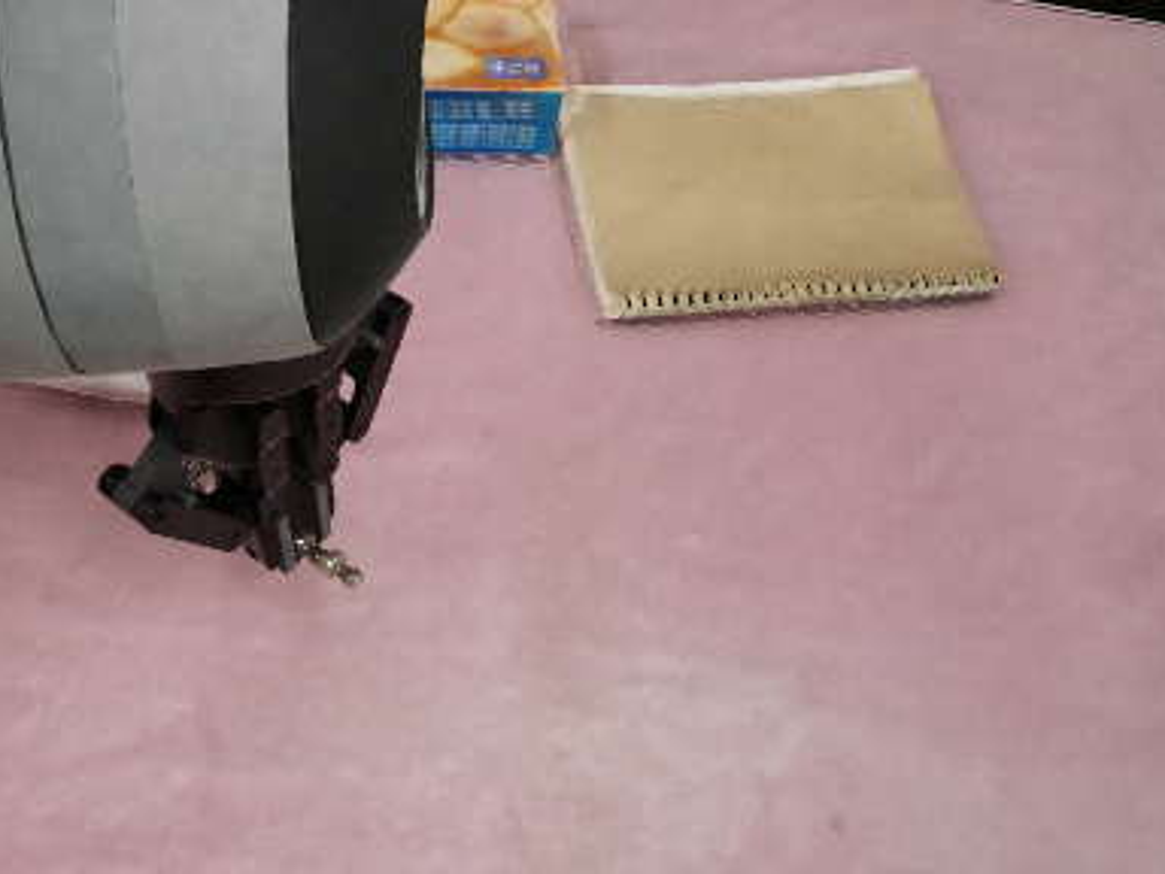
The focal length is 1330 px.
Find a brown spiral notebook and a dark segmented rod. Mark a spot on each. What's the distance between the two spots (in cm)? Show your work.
Brown spiral notebook: at (741, 229), depth ~ 69.3 cm
Dark segmented rod: at (320, 556), depth ~ 50.9 cm
Gap in the image plane ~ 25.7 cm
Depth gap = 69.3 - 50.9 = 18.4 cm
Straight-line distance = sqrt(gap in the image plane**2 + depth gap**2) = sqrt(25.7**2 + 18.4**2) = 31.6 cm
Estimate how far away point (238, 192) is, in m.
0.215
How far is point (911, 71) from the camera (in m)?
0.758
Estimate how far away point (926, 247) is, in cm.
69.7
